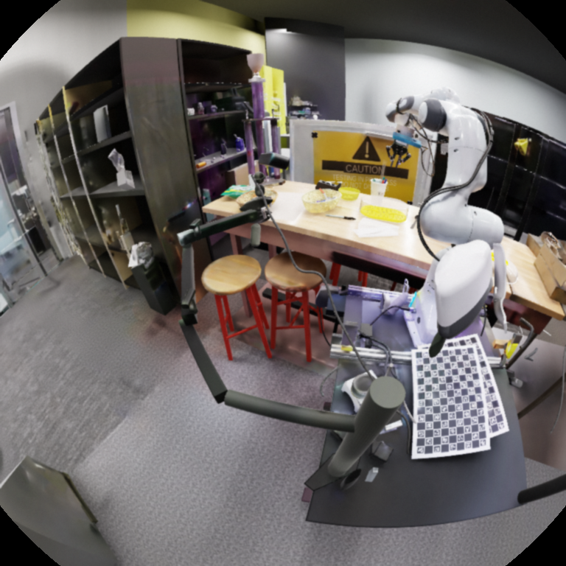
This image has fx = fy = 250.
Input: Can you tell if the surface at column 413, row 498 is closer to the camera than the white napkin at column 365, row 223? Reply YES or NO.
Output: YES
Input: At what distance from the camera does the cardboard carton at column 556, row 275 appear?
Output: about 560 mm
Input: At what distance from the camera does the clear plastic container at column 391, row 208 appear?
Output: about 1015 mm
Input: Depth check: which is nearer the camera, the wooden stool at column 247, row 270 or the yellow basket at column 314, row 209?
Output: the yellow basket
Input: what is distance of the checkered board at column 448, row 418 to the camera
Output: about 437 mm
Input: Give me the depth of the surface at column 552, row 239.
Output: about 706 mm
